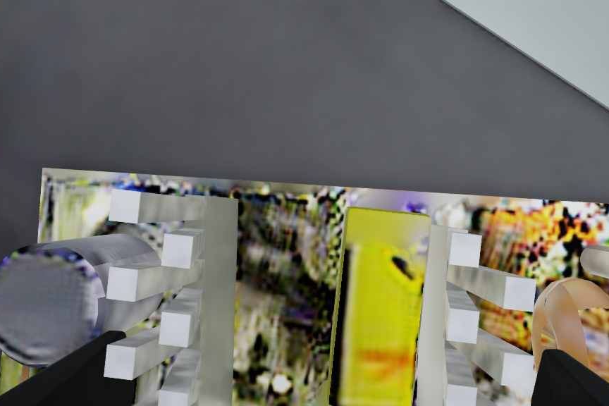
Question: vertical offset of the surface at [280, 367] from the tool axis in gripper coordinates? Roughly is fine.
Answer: It's 2 centimetres down in the gripper's frame.

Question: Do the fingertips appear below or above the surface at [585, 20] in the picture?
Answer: In the picture, the fingertips are below the surface at [585, 20].

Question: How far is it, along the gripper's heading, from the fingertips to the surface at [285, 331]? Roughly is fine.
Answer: The surface at [285, 331] is 3 centimetres ahead.

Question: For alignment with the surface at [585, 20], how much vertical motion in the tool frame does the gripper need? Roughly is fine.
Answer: Jog 5 centimetres up.

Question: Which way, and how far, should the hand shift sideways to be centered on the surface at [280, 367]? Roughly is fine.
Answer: Best guess: 1 centimetre left.

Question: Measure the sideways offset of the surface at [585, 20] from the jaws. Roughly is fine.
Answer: It's 5 centimetres right.

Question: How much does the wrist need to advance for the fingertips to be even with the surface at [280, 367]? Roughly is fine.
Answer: Something like 2 centimetres.

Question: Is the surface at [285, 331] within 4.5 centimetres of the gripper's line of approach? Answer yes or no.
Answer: Yes.

